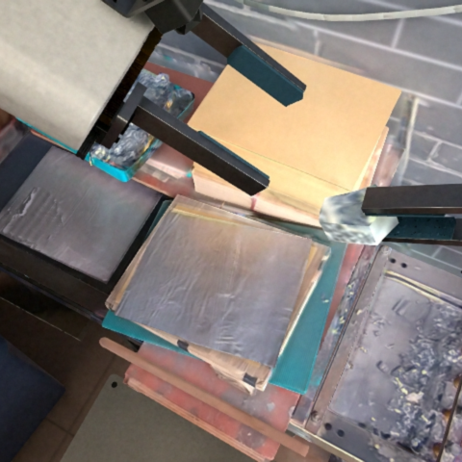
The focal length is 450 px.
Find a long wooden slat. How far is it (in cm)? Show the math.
Position in the image: (131, 358)
Opposite edges: (100, 339), (307, 452)
Apparent size = sqrt((307 - 100)^2 + (452 - 339)^2) = 236 px
Real size ≈ 33.1 cm
Distance from the camera = focal length * real size / apparent size = 450 * 33.1 / 236 = 63.1 cm
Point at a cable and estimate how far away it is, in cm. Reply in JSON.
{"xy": [278, 10], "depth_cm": 67.8}
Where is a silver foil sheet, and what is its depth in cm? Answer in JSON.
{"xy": [191, 277], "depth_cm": 67.8}
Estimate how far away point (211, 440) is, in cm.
88.8
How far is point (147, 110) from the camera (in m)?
0.252
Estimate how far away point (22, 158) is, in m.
0.881
